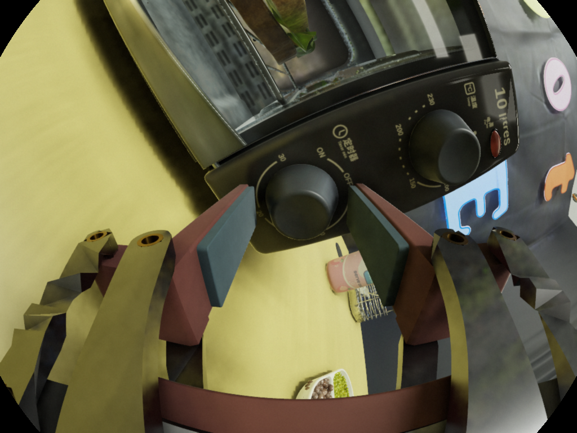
[request] Check whether the distance from the camera to the surface at (x=174, y=185) is below 2.7 in.
A. Yes
B. No
[reply] B. No
[request] Check whether the distance from the camera to the silver wire basket at (x=358, y=314) is below 40 in.
A. No
B. Yes
[reply] B. Yes
[request] Check whether the distance from the camera to the surface at (x=87, y=96) is below 1.5 in.
A. No
B. Yes
[reply] A. No
